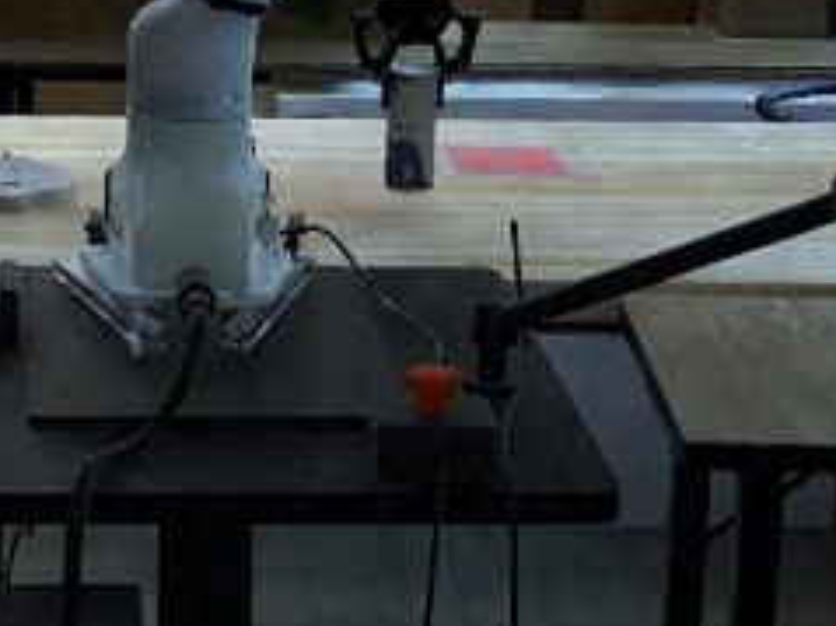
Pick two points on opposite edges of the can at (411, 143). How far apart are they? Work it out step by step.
Physical size ≈ 14.1 cm
Edges: (411, 62), (411, 194)
Size in pixels = 194 - 62 = 132 px
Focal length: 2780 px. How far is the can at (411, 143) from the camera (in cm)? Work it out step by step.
Distance = focal length × physical size / size in pixels = 2780 × 14.1 / 132 = 297.0 cm
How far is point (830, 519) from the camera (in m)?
4.137
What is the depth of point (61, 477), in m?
2.109
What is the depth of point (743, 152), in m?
3.317
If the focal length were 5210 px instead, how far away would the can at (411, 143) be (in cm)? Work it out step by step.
Distance = focal length × physical size / size in pixels = 5210 × 14.1 / 132 = 556.5 cm
